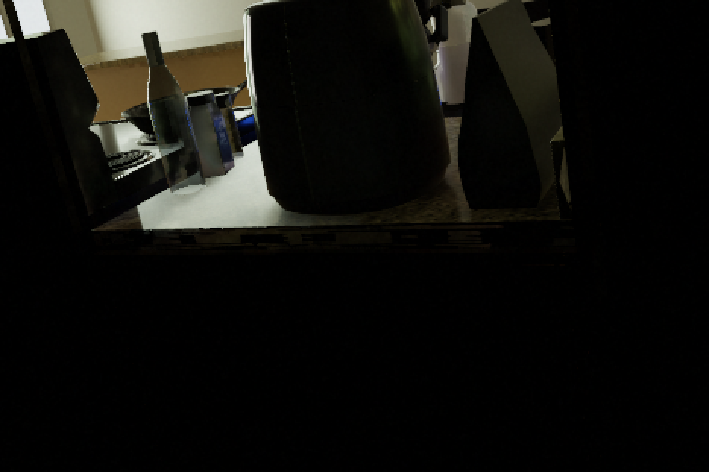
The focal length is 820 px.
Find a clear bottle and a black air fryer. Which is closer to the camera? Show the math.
Clear bottle: at (185, 147), depth: about 149.5 cm
Black air fryer: at (360, 32), depth: about 112.1 cm
Compare the depths: 112.1 < 149.5
Closer: black air fryer
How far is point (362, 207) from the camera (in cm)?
119.0
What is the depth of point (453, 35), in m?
1.98
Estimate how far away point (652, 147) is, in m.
0.96
